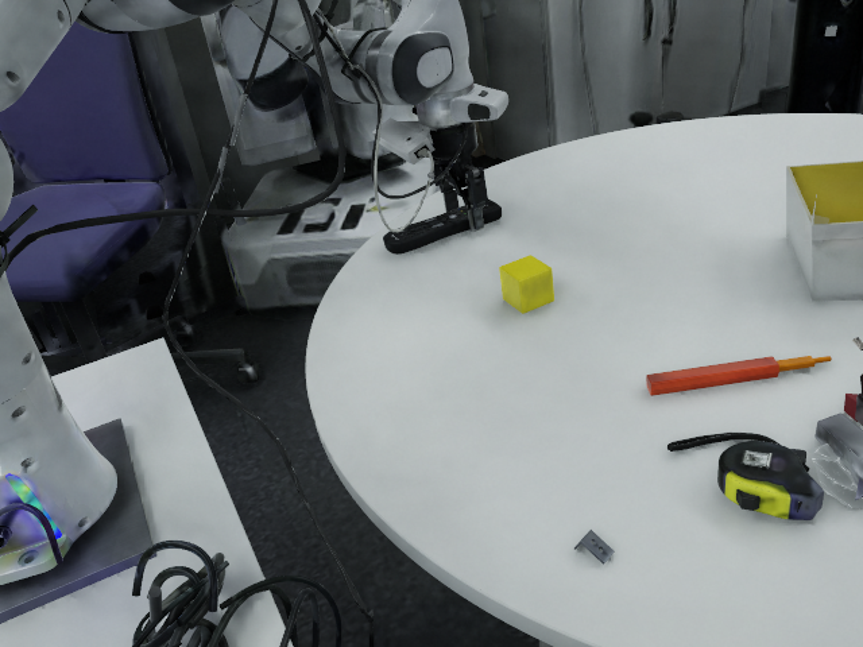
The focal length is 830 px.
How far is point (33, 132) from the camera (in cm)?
214.3
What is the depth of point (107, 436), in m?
0.882
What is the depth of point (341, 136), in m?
0.788
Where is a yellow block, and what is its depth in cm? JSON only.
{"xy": [526, 286], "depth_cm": 103.0}
